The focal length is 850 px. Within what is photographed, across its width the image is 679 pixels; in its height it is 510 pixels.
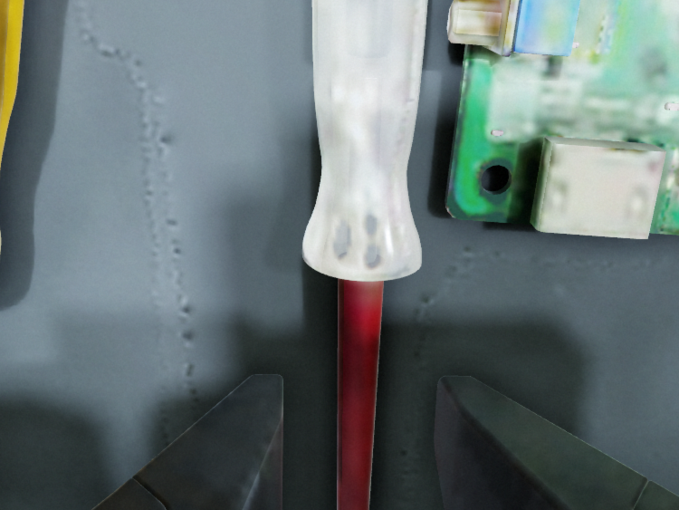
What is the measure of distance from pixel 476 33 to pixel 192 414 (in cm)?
6.7

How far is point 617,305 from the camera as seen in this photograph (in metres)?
0.121

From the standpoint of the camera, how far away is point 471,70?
0.106 m

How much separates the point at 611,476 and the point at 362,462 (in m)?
0.047

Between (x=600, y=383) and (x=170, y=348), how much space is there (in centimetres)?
6.2

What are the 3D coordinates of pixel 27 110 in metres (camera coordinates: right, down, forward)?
(-0.041, -0.019, 0.108)

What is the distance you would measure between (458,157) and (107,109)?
0.046 metres

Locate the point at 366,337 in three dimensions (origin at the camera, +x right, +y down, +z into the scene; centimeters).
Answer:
(0.3, 1.1, 11.2)

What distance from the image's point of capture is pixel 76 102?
0.355 feet

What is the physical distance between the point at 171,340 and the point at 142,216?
0.019 meters

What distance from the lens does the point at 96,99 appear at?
10.8 cm

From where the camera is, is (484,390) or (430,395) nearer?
(484,390)

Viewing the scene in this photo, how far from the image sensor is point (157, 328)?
0.390ft

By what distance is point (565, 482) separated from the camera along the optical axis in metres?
0.076

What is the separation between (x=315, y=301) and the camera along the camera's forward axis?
11.9cm

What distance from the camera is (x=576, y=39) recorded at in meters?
0.105

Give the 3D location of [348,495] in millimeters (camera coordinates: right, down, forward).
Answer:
(1, 34, 120)

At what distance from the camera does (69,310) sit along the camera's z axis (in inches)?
4.62

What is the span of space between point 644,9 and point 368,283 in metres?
0.048
